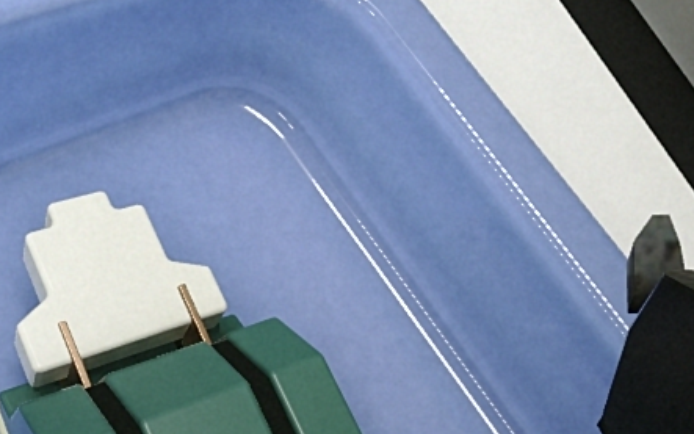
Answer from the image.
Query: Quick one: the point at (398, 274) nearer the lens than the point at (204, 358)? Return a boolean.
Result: false
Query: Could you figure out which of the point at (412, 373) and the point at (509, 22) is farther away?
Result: the point at (509, 22)
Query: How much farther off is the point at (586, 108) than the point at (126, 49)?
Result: about 2.9 inches
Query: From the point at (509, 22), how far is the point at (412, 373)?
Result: about 4.5 inches
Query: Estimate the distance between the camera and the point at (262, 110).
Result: about 7.7 inches
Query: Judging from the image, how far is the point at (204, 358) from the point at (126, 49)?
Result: about 2.9 inches
